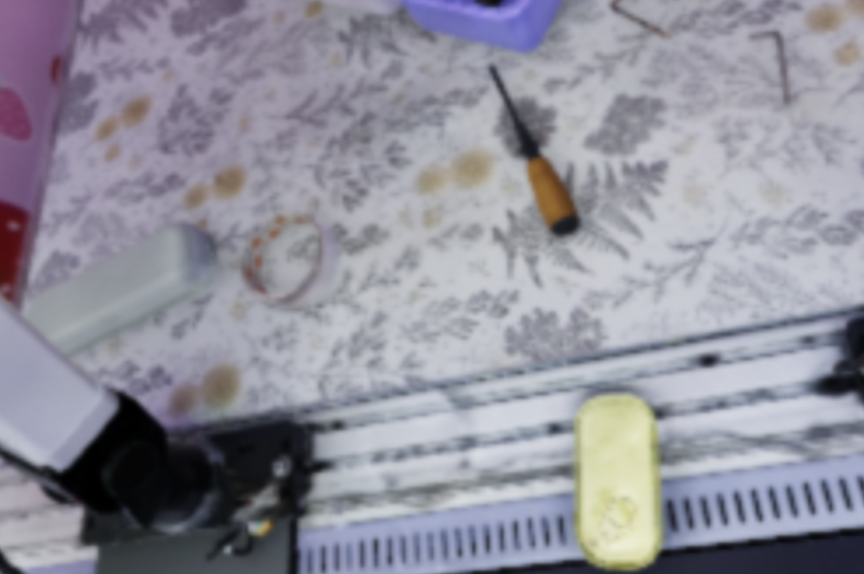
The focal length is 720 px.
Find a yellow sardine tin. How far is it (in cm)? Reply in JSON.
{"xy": [599, 432], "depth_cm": 48.9}
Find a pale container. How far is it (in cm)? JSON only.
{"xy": [180, 260], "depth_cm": 64.6}
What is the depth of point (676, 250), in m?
0.548
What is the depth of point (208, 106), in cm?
76.9
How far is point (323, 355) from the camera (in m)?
0.608
